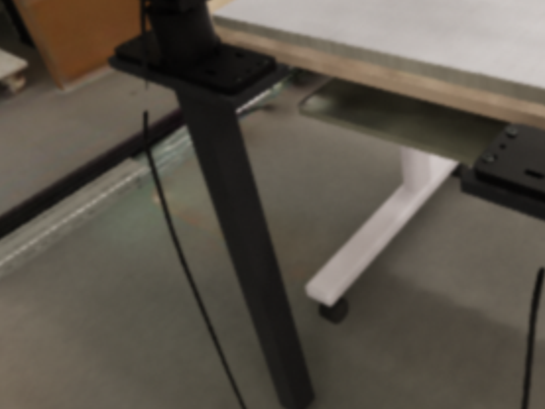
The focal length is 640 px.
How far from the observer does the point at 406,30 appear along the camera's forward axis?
697mm

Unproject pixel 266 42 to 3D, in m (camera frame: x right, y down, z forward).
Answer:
(-0.006, -0.202, 0.785)

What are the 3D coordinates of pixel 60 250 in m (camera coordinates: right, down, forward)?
(-0.475, 0.099, 1.578)

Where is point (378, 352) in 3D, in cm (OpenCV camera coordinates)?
(19.4, 26.3, 115.7)

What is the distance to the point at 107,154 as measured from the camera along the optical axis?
1.769m

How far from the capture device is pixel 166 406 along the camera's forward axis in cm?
118.5

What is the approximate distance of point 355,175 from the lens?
61.17 inches

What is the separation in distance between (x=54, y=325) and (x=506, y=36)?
109.6 cm

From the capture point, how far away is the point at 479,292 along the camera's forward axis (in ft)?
3.946

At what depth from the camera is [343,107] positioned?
740mm

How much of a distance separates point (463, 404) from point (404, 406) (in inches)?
3.80

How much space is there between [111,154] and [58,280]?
0.397m

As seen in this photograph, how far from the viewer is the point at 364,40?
698 millimetres

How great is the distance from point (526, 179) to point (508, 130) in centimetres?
6.1

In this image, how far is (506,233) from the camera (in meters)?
1.299

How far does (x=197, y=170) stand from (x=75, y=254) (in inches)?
14.00

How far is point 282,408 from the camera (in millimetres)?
1124
